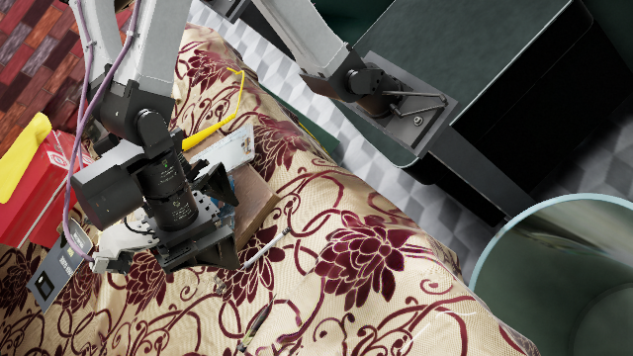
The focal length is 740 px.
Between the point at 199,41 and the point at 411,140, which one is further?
the point at 199,41

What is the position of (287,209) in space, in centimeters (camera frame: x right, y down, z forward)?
(-4.8, 5.1, 121.7)

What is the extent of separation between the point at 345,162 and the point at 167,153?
126.6cm

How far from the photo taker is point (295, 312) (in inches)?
43.33

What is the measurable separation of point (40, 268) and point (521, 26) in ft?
3.740

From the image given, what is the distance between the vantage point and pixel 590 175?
1.627 meters

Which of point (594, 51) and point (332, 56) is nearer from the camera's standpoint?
point (332, 56)

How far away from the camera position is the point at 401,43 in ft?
5.028

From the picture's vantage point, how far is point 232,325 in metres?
1.187

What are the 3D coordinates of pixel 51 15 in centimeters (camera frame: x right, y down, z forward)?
(-57.3, -35.2, 160.0)

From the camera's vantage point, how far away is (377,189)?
2012 mm

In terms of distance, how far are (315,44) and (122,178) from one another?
31.2cm

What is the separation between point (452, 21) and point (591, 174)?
481 mm

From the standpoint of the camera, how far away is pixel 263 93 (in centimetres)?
147.0

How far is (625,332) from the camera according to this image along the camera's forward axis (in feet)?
4.719

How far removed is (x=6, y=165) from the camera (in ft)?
5.461

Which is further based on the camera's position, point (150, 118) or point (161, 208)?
point (161, 208)
